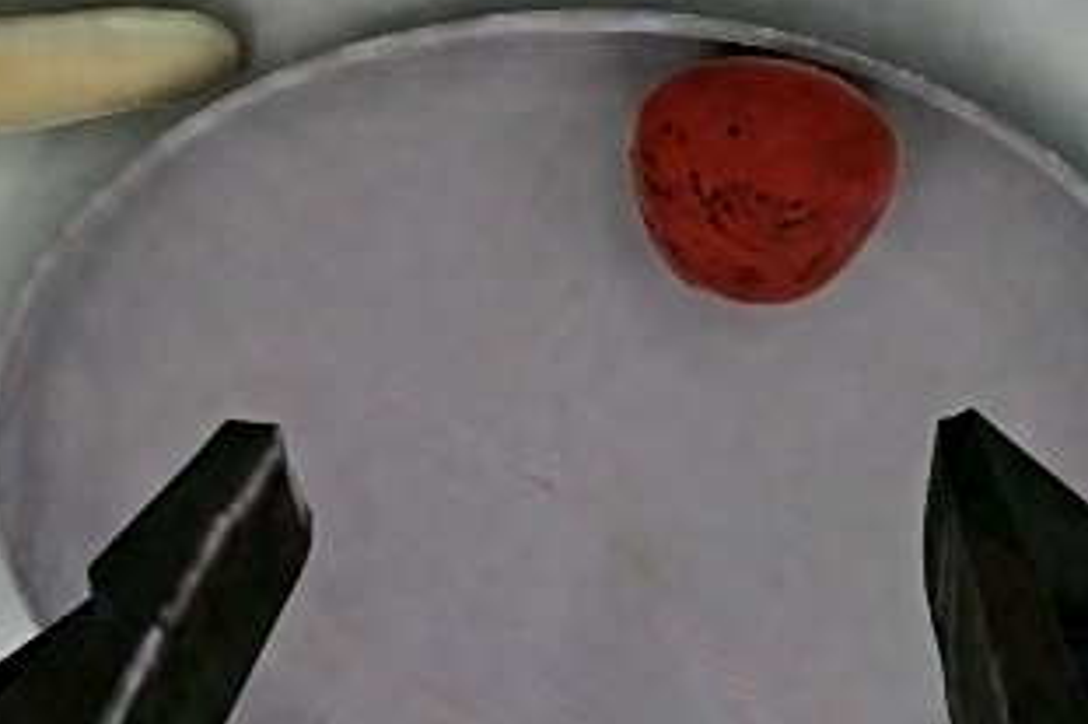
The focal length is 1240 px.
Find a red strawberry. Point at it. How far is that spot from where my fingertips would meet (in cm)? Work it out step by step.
Where the fingertips would meet: at (620, 439), depth ≈ 12.3 cm
Red strawberry: at (771, 218), depth ≈ 19.2 cm
Forward = object depth - fingertip depth = 19.2 - 12.3 = 6.9 cm
Right of the fingertips ≈ 1.9 cm
Down from the fingertips ≈ -2.8 cm
Distance = √(forward² + right² + down²) = √(6.9² + 1.9² + (-2.8)²) = 7.7 cm
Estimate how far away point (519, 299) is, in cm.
24.7
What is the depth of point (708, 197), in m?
0.195
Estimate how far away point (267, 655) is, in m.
0.311
